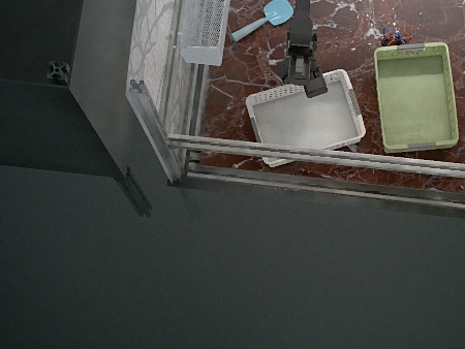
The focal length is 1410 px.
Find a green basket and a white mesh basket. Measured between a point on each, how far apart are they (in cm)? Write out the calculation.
Green basket: at (426, 96), depth ≈ 401.6 cm
White mesh basket: at (192, 52), depth ≈ 374.8 cm
Gap across the image ≈ 64.9 cm
Depth gap = 401.6 − 374.8 = 26.8 cm
Straight-line distance = √(gap across the image² + depth gap²) = √(64.9² + 26.8²) = 70.2 cm
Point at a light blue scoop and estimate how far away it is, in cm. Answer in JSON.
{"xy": [276, 10], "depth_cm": 411.0}
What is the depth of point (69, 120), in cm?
340.9
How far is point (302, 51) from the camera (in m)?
3.78
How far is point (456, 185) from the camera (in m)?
3.98
